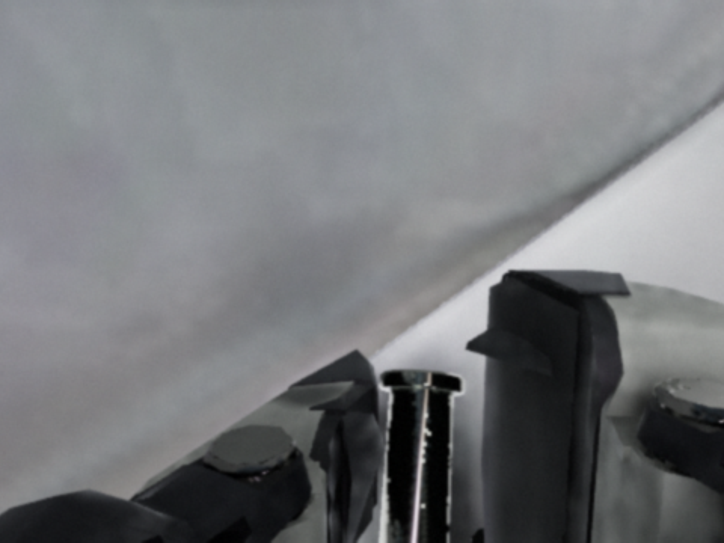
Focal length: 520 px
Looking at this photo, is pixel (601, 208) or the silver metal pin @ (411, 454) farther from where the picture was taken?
pixel (601, 208)

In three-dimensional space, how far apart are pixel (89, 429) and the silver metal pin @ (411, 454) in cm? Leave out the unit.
7.4

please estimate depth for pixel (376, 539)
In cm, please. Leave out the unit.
9.8

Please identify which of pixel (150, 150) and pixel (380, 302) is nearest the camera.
pixel (150, 150)

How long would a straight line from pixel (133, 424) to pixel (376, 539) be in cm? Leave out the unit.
6.2

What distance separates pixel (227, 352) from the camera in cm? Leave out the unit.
12.1

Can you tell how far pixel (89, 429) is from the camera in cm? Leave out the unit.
11.7

